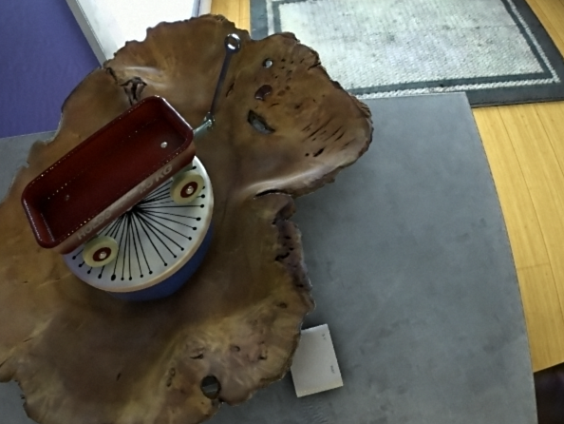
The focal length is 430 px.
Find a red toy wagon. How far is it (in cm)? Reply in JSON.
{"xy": [139, 138], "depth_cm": 24.8}
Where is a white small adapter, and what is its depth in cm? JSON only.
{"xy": [322, 375], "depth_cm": 21.6}
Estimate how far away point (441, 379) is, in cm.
20.8
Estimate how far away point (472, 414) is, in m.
0.193
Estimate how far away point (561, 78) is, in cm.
119.1
